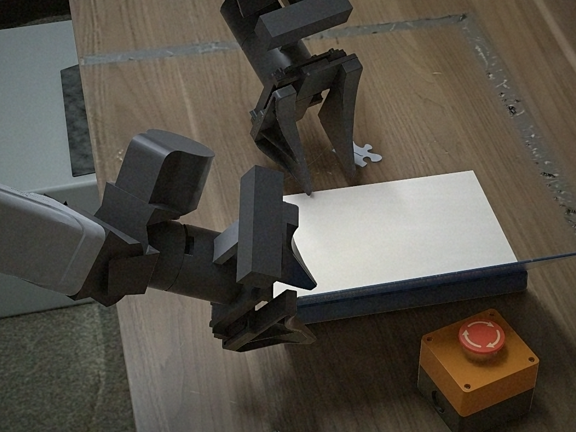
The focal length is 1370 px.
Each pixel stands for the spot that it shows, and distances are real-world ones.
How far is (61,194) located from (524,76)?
3.246ft

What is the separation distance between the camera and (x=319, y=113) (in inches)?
55.59

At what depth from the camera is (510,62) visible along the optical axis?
5.166 feet

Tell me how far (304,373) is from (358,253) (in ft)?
0.47

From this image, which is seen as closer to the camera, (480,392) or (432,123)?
(480,392)

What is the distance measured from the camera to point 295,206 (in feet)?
3.69

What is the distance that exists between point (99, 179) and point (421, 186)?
0.33m

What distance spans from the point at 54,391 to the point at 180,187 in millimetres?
1344

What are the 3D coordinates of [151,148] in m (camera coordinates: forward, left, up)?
(1.041, 0.103, 0.051)

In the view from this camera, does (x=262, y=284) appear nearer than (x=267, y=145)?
Yes

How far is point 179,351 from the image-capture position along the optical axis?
4.092 feet

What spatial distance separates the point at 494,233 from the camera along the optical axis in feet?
4.37

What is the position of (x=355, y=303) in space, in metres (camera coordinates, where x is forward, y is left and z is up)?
(1.263, -0.062, -0.080)

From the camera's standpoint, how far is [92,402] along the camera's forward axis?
2.31m

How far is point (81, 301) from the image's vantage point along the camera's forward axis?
246.9cm

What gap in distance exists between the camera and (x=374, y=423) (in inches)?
46.67

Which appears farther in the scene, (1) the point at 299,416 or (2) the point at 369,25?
(2) the point at 369,25
